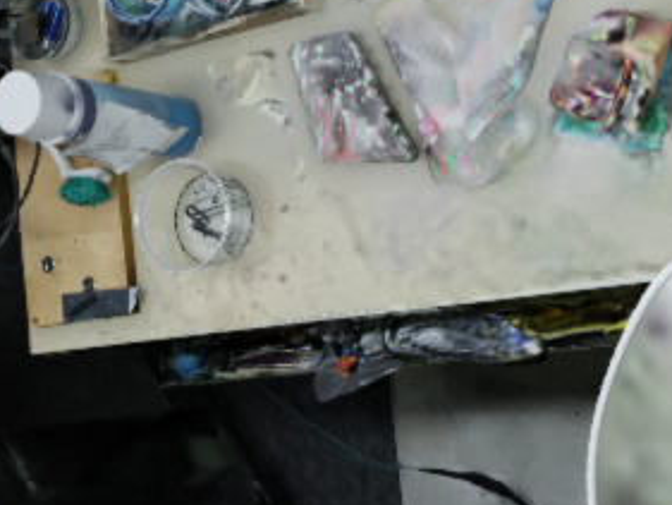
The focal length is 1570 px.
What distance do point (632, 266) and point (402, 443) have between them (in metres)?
1.20

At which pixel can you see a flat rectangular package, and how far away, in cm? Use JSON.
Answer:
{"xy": [345, 123], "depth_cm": 153.1}

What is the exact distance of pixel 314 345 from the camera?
1.81 m

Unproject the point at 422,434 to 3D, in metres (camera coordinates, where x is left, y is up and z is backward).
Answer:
(-0.138, -0.289, -2.535)

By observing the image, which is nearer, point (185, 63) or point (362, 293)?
point (362, 293)

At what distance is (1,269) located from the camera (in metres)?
2.98

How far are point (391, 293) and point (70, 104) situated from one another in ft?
1.16

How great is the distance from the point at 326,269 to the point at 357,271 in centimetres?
3.6

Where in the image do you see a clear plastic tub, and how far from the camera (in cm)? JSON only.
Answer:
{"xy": [178, 257], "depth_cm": 162.0}

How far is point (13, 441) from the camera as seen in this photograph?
2.18 metres

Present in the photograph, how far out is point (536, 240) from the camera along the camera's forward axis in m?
1.45

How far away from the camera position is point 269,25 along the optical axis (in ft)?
5.26

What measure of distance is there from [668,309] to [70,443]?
158.7cm

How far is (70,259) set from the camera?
1.71m

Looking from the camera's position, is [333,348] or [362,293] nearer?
[362,293]

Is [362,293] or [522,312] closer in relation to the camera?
[362,293]

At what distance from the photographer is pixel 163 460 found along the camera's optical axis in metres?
2.41

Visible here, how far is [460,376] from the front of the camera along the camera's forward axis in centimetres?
250.3

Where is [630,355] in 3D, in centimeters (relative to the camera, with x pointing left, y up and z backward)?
(-15.6, -5.4, -83.8)
